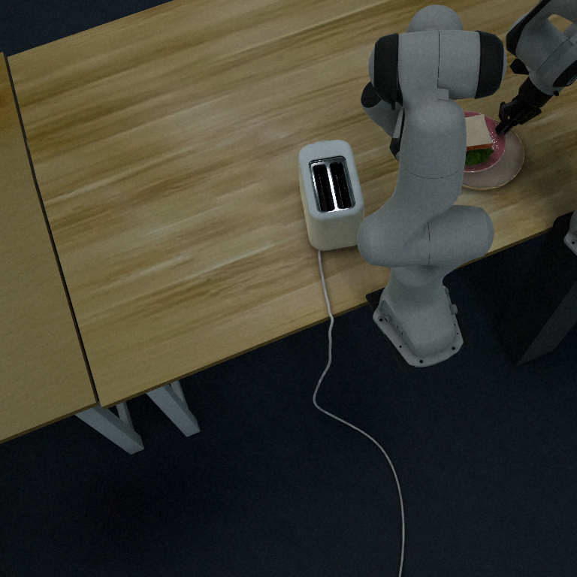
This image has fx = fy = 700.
depth of the white toaster at <328, 219> (m): 1.64
sensor-to-point <498, 24> distance (m): 2.03
estimated 3D distance, the white toaster at <328, 219> to point <304, 564> (m): 1.14
